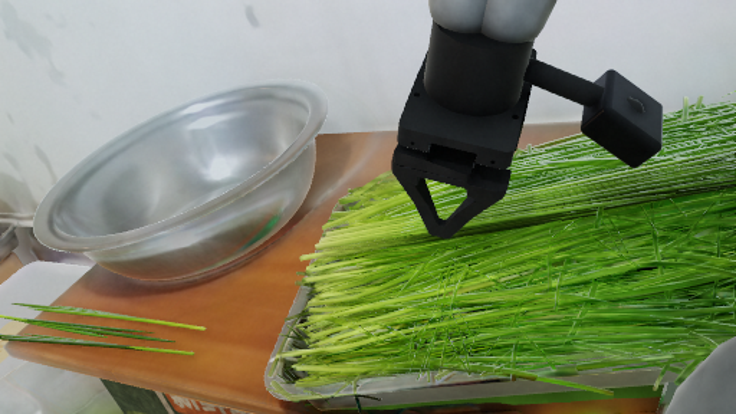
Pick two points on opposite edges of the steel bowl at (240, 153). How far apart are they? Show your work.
Real size: about 27.9 cm
Edge pixels: (66, 251), (324, 122)
Size in the image = sqrt((324 - 66)^2 + (251 - 122)^2) = 288 px
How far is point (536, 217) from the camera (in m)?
0.520
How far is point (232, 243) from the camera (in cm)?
75.2
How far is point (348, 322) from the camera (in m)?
0.548
